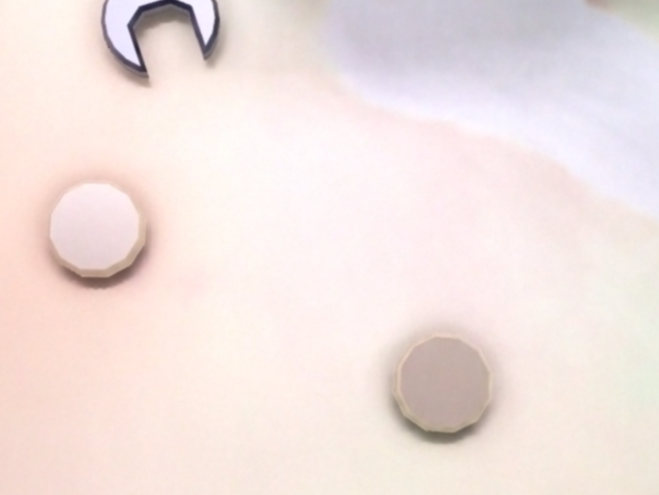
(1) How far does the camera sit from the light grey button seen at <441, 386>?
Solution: 164 mm.
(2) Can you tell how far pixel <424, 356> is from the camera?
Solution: 164 mm.
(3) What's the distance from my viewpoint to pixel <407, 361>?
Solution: 164 mm.
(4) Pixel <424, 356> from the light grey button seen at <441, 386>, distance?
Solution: 5 mm.
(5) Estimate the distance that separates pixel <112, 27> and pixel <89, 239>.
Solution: 37 mm.
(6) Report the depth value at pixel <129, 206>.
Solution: 166 mm.
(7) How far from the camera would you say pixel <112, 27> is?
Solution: 172 mm.
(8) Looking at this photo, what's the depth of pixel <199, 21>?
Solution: 173 mm.
